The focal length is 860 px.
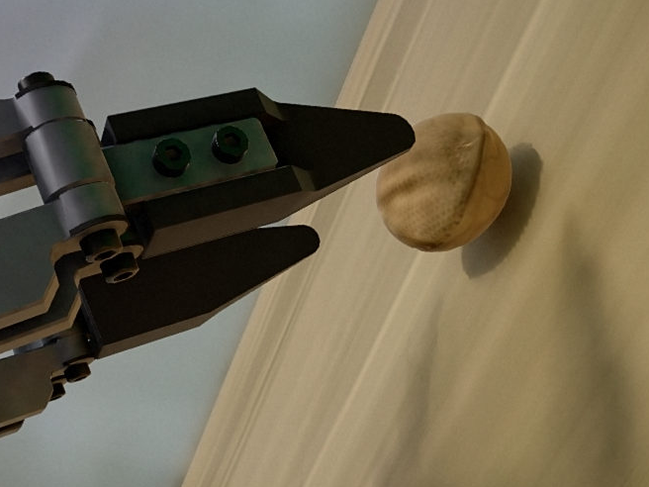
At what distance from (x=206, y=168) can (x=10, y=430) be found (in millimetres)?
89

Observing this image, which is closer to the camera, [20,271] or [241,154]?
[20,271]

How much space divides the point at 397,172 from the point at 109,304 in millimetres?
71

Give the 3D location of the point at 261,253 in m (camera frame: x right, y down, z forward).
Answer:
(-0.015, 0.003, 0.209)

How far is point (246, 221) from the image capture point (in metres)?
0.14

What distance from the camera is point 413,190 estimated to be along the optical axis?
0.633ft

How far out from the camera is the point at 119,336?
0.618ft

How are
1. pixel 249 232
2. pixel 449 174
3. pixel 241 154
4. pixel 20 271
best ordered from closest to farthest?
pixel 20 271
pixel 241 154
pixel 449 174
pixel 249 232

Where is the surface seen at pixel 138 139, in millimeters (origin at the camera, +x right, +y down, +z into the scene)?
(-29, -16, 134)

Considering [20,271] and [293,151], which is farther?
[293,151]

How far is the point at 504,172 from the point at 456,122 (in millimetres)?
16

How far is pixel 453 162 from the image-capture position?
189 millimetres

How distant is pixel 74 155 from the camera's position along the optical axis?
4.59 inches

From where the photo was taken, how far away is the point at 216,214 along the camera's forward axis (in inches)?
5.27

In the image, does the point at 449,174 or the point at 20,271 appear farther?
the point at 449,174

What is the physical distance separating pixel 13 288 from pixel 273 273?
0.10 metres

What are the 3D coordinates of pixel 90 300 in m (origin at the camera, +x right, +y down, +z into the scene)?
(-0.051, 0.013, 0.189)

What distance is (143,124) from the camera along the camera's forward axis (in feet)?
0.44

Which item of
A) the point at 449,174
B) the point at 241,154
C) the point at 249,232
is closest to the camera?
the point at 241,154

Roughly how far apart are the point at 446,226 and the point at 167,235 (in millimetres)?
80

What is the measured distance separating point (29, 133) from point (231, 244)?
0.09 m

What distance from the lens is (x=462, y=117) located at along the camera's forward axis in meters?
0.20

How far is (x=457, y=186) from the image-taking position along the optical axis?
189 mm
